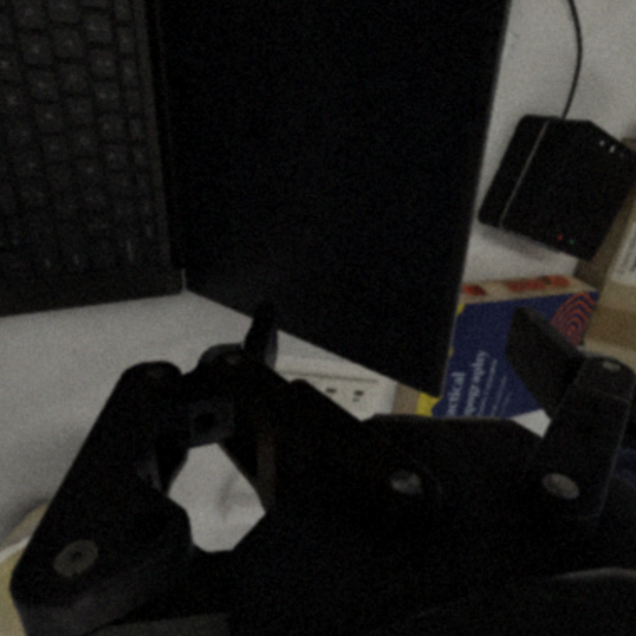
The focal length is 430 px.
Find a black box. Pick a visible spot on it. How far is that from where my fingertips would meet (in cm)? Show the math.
Where the fingertips would meet: at (390, 313), depth ≈ 17.1 cm
Black box: at (569, 185), depth ≈ 41.0 cm
Ahead = object depth - fingertip depth = 41.0 - 17.1 = 23.9 cm
Right of the fingertips ≈ 20.6 cm
Down from the fingertips ≈ -10.4 cm
Total distance = √(ahead² + right² + down²) = √(23.9² + 20.6² + (-10.4)²) = 33.2 cm
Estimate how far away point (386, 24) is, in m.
0.197
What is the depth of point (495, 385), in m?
0.524
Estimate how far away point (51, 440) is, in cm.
37.0
